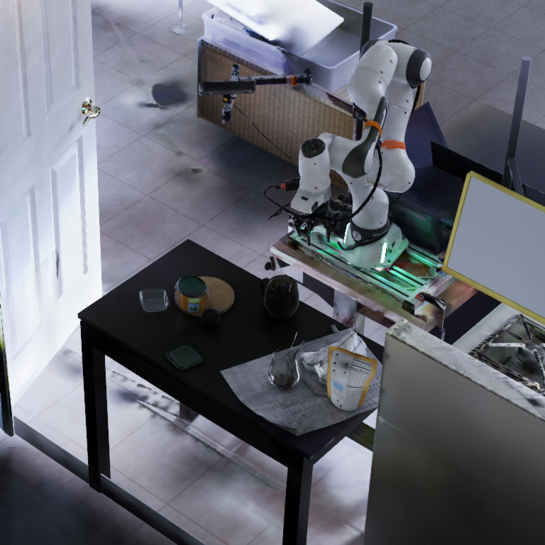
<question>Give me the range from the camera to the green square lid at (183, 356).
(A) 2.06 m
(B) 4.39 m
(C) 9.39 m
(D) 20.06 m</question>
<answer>B</answer>
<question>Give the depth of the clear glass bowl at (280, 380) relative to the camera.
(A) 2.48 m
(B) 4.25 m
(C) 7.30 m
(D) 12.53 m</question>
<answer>B</answer>
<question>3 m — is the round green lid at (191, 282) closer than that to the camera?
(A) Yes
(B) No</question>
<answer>B</answer>
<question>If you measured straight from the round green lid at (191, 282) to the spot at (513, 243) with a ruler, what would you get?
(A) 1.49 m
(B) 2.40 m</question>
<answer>A</answer>
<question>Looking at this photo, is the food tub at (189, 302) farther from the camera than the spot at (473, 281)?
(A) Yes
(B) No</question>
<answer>A</answer>
